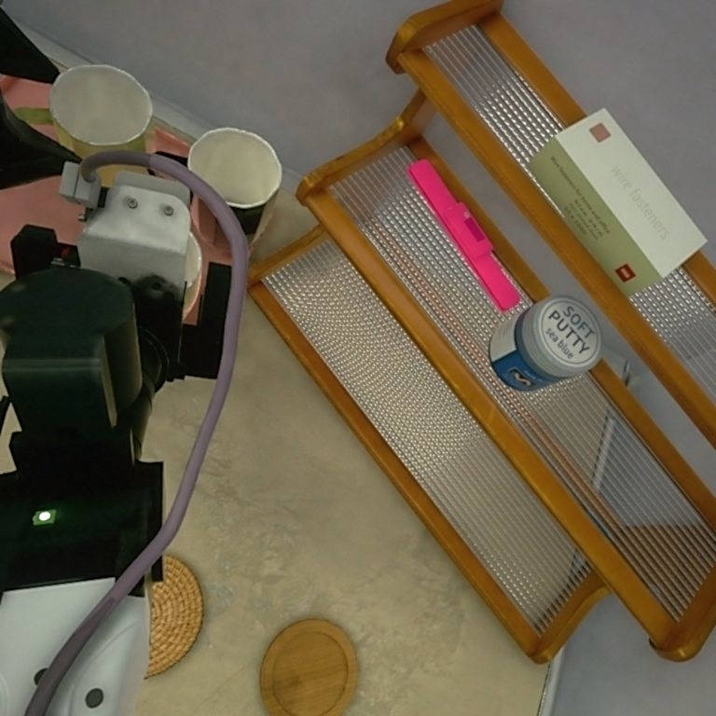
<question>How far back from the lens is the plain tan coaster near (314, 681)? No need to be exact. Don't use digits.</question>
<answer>forty-nine centimetres</answer>
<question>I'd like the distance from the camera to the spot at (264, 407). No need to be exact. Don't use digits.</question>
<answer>fifty-five centimetres</answer>
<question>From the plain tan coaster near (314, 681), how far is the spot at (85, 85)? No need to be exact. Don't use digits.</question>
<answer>fifty-eight centimetres</answer>
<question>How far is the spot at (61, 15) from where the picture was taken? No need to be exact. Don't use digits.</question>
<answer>fifty-nine centimetres</answer>
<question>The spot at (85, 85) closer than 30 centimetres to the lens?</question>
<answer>no</answer>
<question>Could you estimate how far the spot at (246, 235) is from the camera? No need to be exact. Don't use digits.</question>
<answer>fifty-three centimetres</answer>
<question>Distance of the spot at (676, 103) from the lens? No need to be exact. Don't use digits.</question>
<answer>forty-one centimetres</answer>
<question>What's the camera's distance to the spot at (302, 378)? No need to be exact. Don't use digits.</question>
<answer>fifty-seven centimetres</answer>
